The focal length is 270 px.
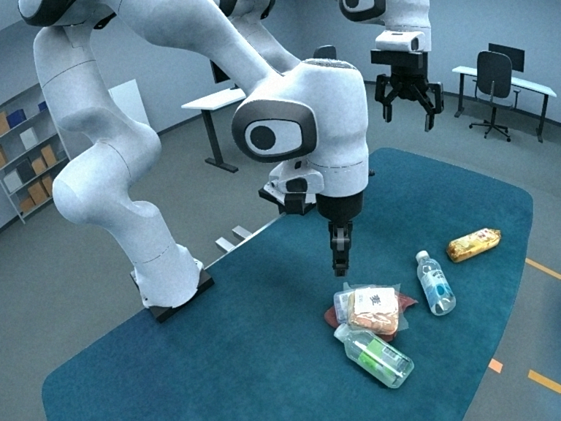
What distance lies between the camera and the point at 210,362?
469mm

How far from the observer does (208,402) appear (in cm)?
39.8

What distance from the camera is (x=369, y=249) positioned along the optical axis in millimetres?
654

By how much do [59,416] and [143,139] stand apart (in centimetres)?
66.3

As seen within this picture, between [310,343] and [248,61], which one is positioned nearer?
[248,61]

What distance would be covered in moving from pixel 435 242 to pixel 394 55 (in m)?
0.48

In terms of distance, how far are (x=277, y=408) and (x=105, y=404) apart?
37.3 cm

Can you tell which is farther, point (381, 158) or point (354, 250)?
point (381, 158)

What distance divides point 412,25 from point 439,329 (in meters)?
0.57

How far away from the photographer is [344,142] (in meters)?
0.32

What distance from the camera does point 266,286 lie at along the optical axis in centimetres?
61.3

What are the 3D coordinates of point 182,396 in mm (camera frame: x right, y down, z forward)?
(-189, 357, 408)

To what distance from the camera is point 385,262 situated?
612mm

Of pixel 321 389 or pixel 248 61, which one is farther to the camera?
pixel 321 389

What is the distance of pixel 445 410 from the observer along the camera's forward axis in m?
0.31

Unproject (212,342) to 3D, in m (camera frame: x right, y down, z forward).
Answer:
(-0.141, 0.276, 0.507)

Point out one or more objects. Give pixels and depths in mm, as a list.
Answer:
- yellow snack package (477, 246): 544 mm
- packaged bread (361, 313): 422 mm

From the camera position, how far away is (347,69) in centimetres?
27.2
